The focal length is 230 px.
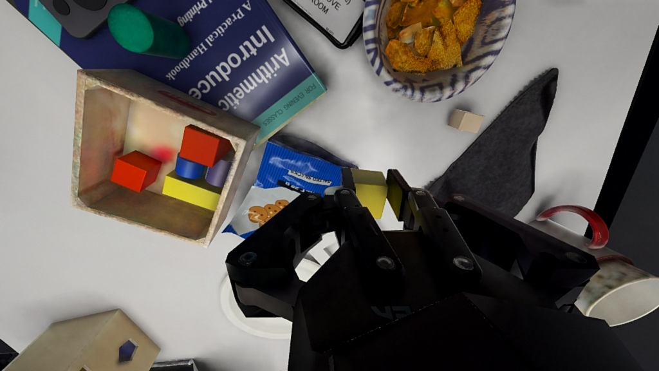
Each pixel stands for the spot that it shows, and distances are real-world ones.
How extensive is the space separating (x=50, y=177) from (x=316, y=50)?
398mm

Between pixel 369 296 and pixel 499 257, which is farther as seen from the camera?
pixel 499 257

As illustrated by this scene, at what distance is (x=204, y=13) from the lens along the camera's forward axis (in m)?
0.210

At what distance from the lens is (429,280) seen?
0.076 metres

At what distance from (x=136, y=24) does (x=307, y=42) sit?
0.157 metres

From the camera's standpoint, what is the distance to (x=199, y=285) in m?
0.417

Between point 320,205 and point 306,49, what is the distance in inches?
8.78

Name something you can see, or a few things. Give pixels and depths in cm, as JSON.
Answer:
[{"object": "green cylinder", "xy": [152, 40], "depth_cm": 17.1}, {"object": "red short block", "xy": [134, 170], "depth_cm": 23.7}]

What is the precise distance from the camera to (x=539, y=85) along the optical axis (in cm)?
28.2

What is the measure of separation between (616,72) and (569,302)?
395 millimetres

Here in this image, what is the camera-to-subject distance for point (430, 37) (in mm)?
252

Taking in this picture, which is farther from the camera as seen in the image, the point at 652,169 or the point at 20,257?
the point at 652,169

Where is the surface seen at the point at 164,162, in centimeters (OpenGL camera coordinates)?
(-18.9, 2.6, -26.4)

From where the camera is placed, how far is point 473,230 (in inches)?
4.81

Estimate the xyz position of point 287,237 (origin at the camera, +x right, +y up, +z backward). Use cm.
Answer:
(-1.8, -2.2, -9.8)

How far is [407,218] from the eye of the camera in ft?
0.441

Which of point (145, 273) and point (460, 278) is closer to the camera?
point (460, 278)

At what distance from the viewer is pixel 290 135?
0.308 m
